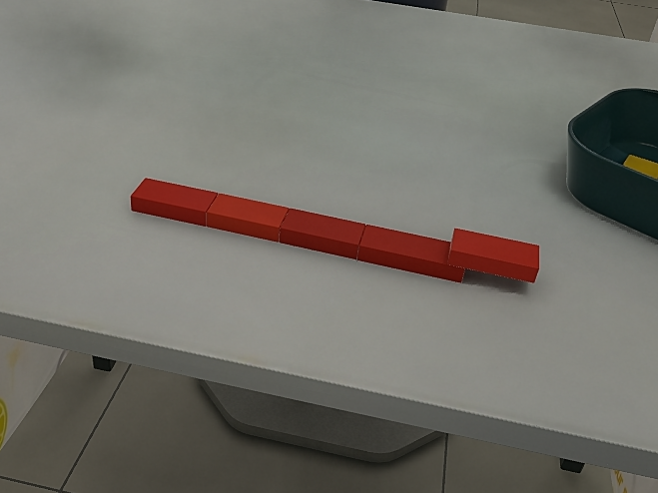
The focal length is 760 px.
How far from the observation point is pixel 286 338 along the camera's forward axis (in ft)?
1.534

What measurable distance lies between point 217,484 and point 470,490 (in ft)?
1.385

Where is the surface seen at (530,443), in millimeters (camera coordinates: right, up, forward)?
(116, -113, 441)

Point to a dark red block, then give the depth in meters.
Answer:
(332, 238), 0.533 meters

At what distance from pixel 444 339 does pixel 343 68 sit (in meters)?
0.409

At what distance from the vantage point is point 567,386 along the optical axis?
18.08 inches

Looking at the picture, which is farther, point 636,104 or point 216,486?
point 216,486

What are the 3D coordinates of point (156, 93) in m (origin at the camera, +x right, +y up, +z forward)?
(-0.164, 0.145, 0.715)

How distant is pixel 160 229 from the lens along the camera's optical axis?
0.545 m

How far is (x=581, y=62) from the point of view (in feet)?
2.879

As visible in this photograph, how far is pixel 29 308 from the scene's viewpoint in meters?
0.466

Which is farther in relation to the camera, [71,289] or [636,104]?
[636,104]

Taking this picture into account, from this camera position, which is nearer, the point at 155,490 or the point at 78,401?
the point at 155,490

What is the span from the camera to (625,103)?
69.2 cm

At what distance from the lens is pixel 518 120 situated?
29.20 inches

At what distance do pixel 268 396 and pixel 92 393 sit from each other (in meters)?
0.318

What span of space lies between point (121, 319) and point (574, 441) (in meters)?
0.276

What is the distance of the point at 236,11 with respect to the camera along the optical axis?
906 mm
